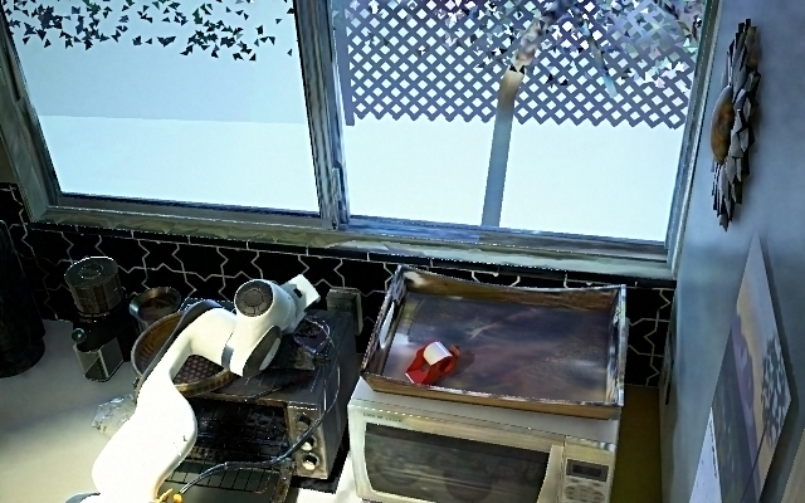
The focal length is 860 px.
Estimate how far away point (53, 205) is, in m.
2.267
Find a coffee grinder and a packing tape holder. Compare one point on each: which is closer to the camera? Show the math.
Coffee grinder: pixel (108, 348), depth: about 219.8 cm
Packing tape holder: pixel (438, 353), depth: about 170.0 cm
Depths: 170.0 < 219.8
Answer: packing tape holder
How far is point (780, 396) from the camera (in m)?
0.859
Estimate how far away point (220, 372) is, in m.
1.768
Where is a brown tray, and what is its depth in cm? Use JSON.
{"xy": [537, 357], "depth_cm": 176.9}
